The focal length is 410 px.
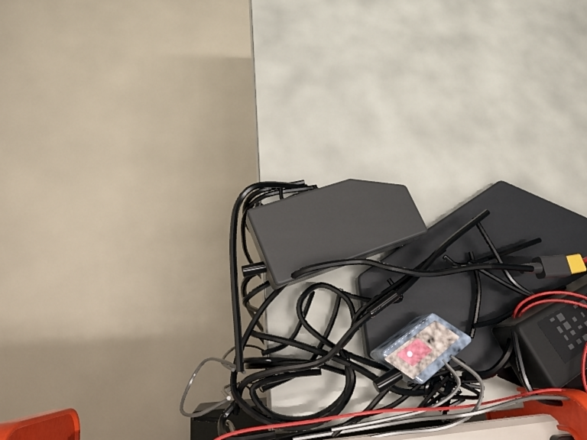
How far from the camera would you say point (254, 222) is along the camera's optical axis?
13.22 inches

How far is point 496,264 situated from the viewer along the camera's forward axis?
0.33 m

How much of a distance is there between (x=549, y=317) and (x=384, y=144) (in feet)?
0.72

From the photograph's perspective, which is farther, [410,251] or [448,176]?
[448,176]

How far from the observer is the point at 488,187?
0.42m

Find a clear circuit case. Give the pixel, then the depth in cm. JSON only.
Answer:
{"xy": [417, 349], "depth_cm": 31.5}

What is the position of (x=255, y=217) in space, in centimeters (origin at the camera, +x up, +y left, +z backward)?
(0.2, 3.1, -33.8)

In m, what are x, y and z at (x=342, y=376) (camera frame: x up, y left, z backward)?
(-0.133, -0.042, -0.346)

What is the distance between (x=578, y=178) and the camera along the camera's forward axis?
455 millimetres

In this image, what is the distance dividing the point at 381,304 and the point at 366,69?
10.94 inches

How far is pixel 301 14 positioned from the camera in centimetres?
47.6

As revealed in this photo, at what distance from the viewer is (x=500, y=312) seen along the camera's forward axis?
1.217 ft

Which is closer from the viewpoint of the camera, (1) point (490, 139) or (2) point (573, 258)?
(2) point (573, 258)

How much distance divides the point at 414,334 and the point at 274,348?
0.11 metres

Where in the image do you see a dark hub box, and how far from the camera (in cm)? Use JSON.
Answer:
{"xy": [375, 225], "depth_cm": 35.1}

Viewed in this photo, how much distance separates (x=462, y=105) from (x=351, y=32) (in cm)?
15.4

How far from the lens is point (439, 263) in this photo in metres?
0.38

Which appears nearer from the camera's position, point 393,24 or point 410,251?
point 410,251

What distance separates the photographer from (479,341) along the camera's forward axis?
1.176 feet
